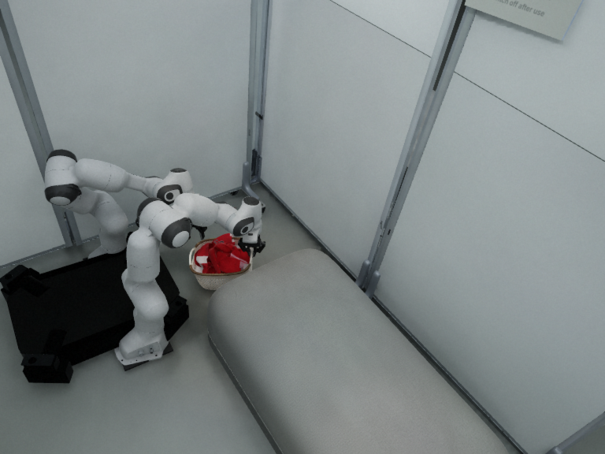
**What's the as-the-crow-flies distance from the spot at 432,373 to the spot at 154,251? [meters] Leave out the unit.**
1.07

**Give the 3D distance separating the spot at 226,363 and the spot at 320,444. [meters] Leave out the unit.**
0.55

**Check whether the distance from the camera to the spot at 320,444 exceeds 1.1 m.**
Yes

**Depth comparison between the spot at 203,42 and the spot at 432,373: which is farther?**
spot at 203,42

